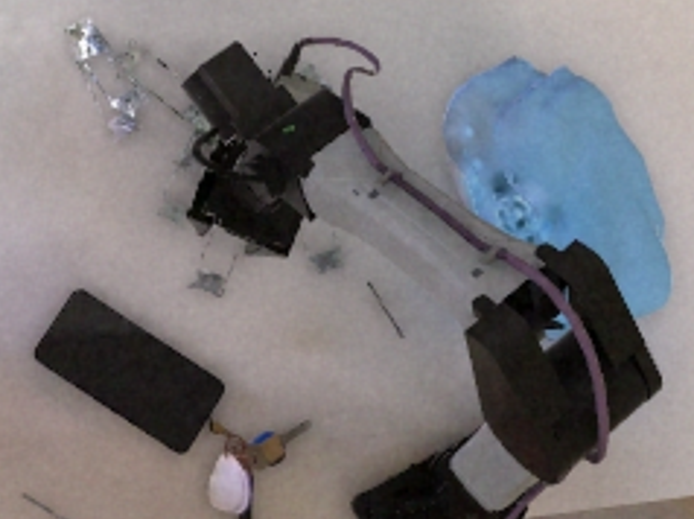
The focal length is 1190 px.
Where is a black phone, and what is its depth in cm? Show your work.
Pixel: (158, 395)
Endpoints: (53, 321), (206, 422)
Apparent size = √((206 - 53)² + (422 - 321)²) = 183 px
Actual size ≈ 16.5 cm
Distance = focal length × actual size / apparent size = 1190 × 16.5 / 183 = 107.3 cm
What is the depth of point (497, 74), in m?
1.169
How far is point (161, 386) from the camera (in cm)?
107.0
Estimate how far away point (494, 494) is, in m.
0.905
